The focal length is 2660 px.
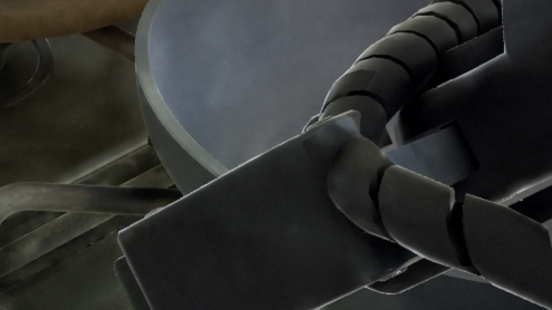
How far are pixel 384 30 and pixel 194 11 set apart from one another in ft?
0.237

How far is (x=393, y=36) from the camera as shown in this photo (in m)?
0.458

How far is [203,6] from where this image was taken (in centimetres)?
77.7

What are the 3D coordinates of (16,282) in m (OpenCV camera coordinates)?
(-0.075, 0.037, 0.768)

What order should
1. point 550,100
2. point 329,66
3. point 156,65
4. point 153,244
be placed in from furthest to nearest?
point 329,66 → point 156,65 → point 153,244 → point 550,100

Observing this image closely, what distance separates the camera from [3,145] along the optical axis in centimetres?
84.9

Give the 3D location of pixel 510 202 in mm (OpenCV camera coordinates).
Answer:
(67, 13, 756)

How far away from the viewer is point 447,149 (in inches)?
17.40

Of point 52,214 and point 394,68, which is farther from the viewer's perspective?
point 52,214

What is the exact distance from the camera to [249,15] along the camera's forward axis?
31.20 inches

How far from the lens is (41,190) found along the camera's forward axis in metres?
0.739

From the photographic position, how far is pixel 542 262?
0.394 meters

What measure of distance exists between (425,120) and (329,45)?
36.5 centimetres

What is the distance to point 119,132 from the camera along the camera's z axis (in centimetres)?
86.4

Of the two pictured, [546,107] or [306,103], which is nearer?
[546,107]

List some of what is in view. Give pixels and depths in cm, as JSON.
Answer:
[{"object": "burner grate", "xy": [26, 248], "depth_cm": 77.1}]

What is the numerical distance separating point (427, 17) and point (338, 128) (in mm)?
51

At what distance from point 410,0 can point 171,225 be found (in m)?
0.379
